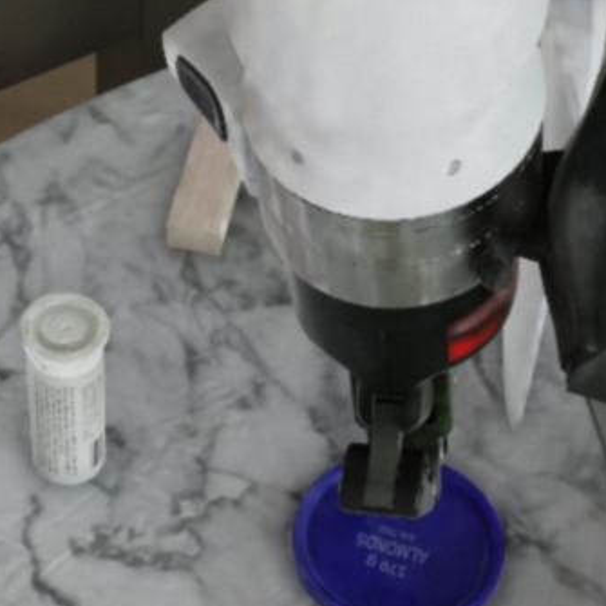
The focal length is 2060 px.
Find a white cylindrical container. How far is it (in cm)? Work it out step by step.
Location: (60, 431)
Opposite edges: (30, 422), (104, 418)
Size in pixels = √((104 − 30)² + (422 − 418)²) = 74 px
Real size ≈ 2.9 cm
Depth = focal length × real size ÷ size in pixels = 2060 × 2.9 ÷ 74 = 80.7 cm
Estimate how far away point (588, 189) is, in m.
0.626
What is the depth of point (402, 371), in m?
0.661
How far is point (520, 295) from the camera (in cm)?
85.5
